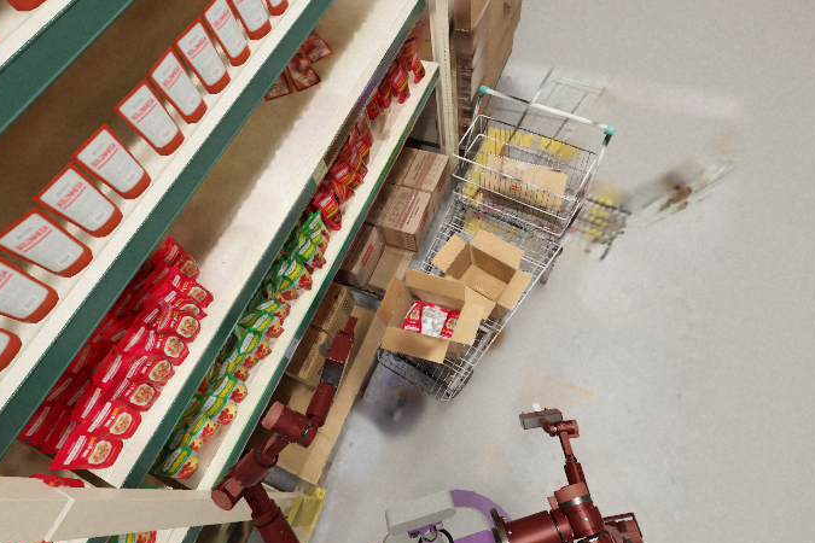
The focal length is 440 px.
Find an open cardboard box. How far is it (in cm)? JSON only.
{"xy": [465, 327], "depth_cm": 176.2}
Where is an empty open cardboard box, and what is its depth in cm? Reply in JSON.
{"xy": [492, 286], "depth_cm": 228.7}
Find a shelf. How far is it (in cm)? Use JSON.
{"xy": [391, 132], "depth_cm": 219.2}
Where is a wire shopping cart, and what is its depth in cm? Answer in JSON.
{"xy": [459, 209], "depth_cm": 250.1}
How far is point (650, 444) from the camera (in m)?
2.183
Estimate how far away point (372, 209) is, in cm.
266.4
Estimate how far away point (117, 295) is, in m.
1.078
